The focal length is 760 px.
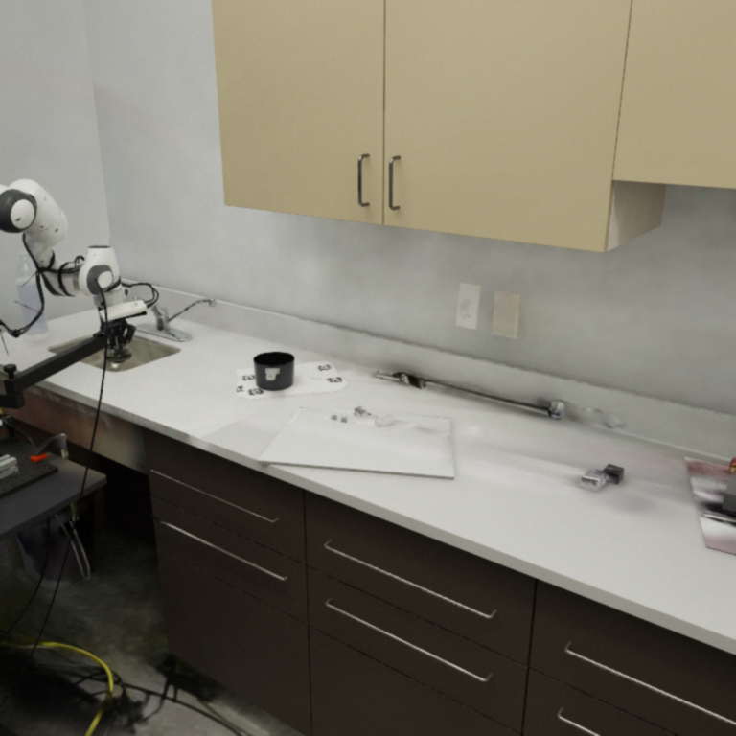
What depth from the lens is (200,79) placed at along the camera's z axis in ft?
7.633

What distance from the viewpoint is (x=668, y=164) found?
1279mm

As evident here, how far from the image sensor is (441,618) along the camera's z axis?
5.017ft

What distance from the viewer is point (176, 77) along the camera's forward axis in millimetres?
2384

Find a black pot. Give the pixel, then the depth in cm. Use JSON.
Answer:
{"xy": [275, 369], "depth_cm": 202.4}

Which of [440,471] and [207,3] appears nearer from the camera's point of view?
[440,471]

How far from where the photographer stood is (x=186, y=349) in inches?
94.40

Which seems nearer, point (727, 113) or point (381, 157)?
point (727, 113)

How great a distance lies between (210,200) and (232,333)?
43.6cm

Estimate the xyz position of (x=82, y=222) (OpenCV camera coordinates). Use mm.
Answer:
(-1045, -532, 2786)

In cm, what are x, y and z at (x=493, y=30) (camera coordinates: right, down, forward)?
(22.9, -61.8, 139.1)

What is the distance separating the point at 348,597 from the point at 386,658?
0.508 ft

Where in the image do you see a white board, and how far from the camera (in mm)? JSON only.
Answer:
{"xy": [389, 440], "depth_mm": 1768}

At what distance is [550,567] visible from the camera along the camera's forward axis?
1.317m

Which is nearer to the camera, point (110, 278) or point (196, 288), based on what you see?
point (110, 278)

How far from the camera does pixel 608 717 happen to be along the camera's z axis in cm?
135.6

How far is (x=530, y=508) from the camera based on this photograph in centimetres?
150.2

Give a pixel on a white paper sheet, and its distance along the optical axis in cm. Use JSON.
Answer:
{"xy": [310, 372], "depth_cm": 220.0}

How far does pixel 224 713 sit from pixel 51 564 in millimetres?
870

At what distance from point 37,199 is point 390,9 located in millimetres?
997
